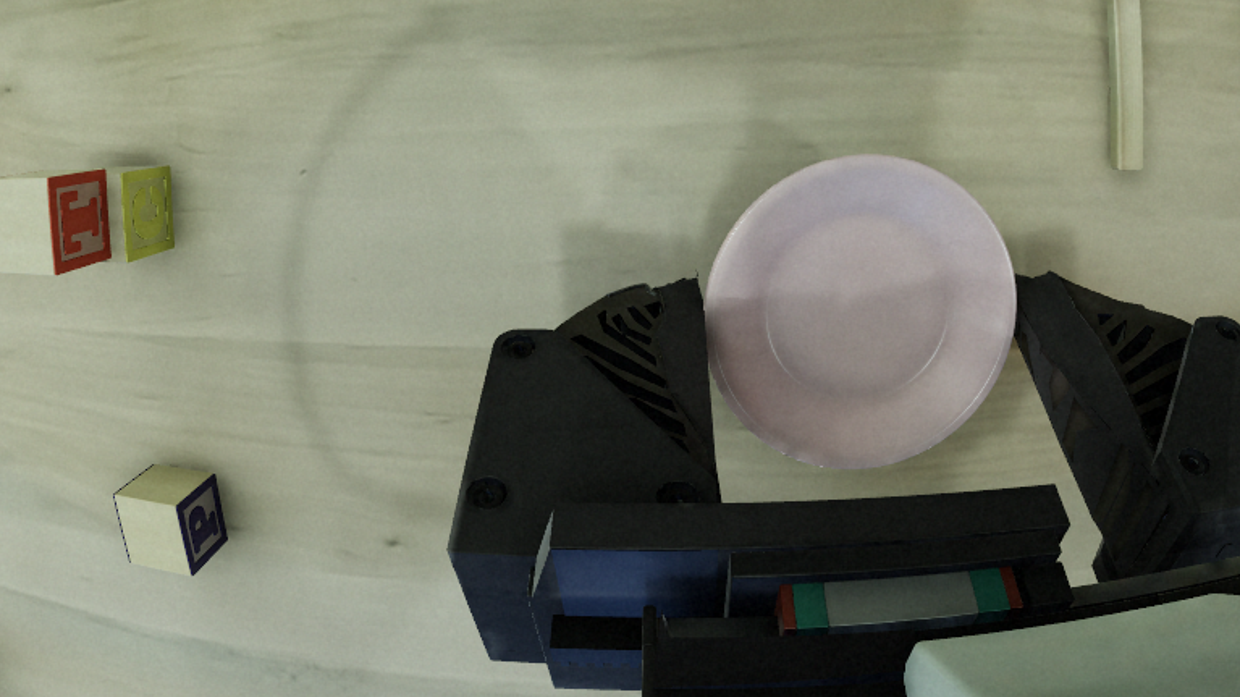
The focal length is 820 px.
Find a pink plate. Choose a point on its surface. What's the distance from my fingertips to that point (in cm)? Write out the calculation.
Where the fingertips would meet: at (859, 272), depth ~ 20.1 cm
Pink plate: at (902, 285), depth ~ 20.0 cm
Forward = object depth - fingertip depth = 20.0 - 20.1 = -0.1 cm
Right of the fingertips ~ 1.1 cm
Down from the fingertips ~ 0.3 cm
Straight-line distance = sqrt(forward**2 + right**2 + down**2) = sqrt((-0.1)**2 + 1.1**2 + 0.3**2) = 1.1 cm
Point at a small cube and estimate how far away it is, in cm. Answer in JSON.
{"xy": [172, 524], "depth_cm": 23.4}
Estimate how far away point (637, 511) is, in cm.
10.3
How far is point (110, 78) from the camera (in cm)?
23.6
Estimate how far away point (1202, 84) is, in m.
0.24
